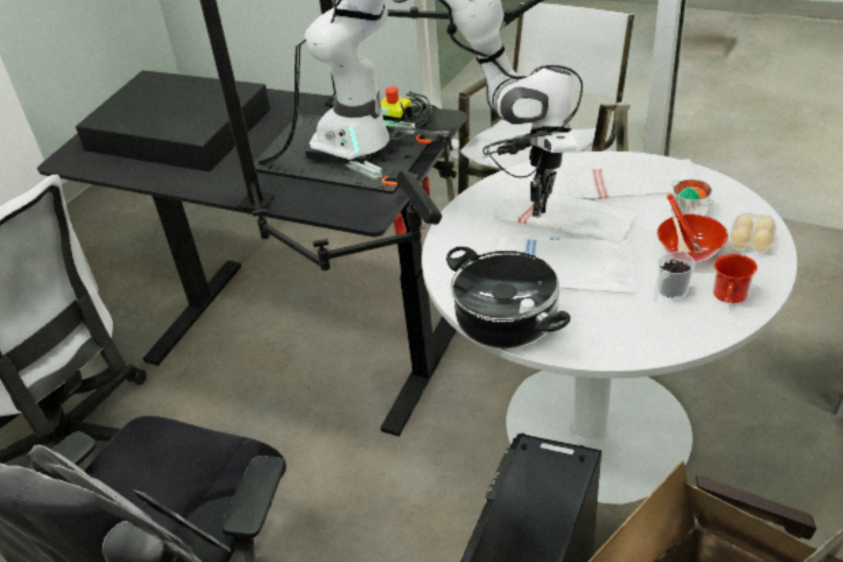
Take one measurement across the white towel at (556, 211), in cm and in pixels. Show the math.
Physical size ≈ 34.6 cm
Endpoints: (503, 201), (629, 226)
Apparent size = √((629 - 503)² + (226 - 201)²) = 128 px
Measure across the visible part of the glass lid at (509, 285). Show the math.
Physical size ≈ 24.7 cm
Endpoints: (450, 285), (558, 285)
Apparent size = 558 - 450 = 108 px
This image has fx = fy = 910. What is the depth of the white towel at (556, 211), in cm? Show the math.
Depth = focal length × physical size / apparent size = 910 × 34.6 / 128 = 246.0 cm
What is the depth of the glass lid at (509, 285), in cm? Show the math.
Depth = focal length × physical size / apparent size = 910 × 24.7 / 108 = 208.1 cm
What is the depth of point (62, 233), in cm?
249.1
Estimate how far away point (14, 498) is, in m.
1.62
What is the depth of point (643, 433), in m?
2.75
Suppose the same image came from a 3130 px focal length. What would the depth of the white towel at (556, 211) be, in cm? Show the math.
Depth = focal length × physical size / apparent size = 3130 × 34.6 / 128 = 846.1 cm
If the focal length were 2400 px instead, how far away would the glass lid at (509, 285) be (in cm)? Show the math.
Depth = focal length × physical size / apparent size = 2400 × 24.7 / 108 = 548.9 cm
